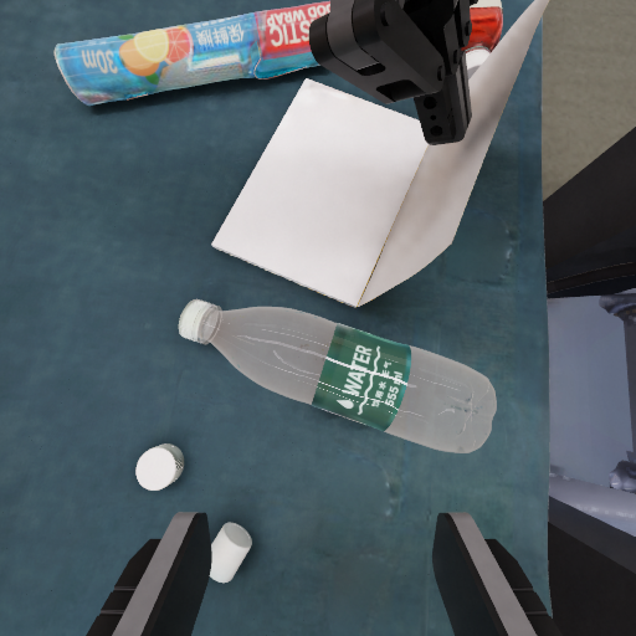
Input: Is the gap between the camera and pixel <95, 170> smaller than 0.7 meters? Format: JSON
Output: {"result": true}
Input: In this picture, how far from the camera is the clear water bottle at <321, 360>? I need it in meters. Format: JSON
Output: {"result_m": 0.200}
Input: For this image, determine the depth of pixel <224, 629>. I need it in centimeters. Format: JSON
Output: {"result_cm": 22.0}
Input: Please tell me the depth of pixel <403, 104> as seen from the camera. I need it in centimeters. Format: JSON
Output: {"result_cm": 32.0}
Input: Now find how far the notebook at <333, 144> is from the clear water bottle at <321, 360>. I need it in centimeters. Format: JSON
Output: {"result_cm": 22.5}
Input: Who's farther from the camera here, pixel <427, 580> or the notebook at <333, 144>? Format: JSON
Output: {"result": "notebook at <333, 144>"}
